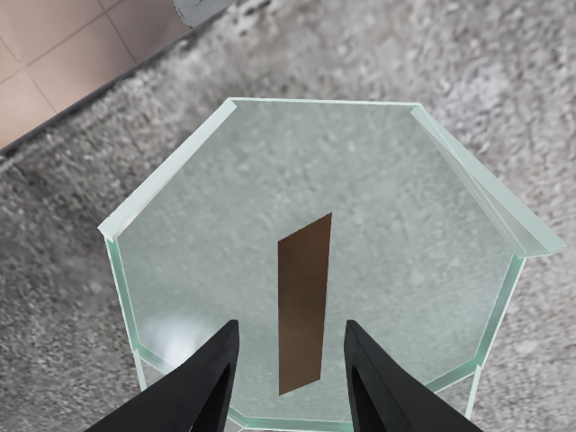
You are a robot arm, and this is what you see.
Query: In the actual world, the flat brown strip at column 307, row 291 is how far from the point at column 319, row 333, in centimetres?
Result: about 2.0 centimetres
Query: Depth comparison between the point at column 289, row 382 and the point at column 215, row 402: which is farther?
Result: the point at column 289, row 382
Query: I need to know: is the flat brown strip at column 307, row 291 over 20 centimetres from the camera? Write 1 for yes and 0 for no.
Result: 0
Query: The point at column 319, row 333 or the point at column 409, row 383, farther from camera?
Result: the point at column 319, row 333
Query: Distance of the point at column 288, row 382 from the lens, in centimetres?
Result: about 11.6 centimetres
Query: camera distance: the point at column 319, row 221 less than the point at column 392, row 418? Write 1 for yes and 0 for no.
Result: 0
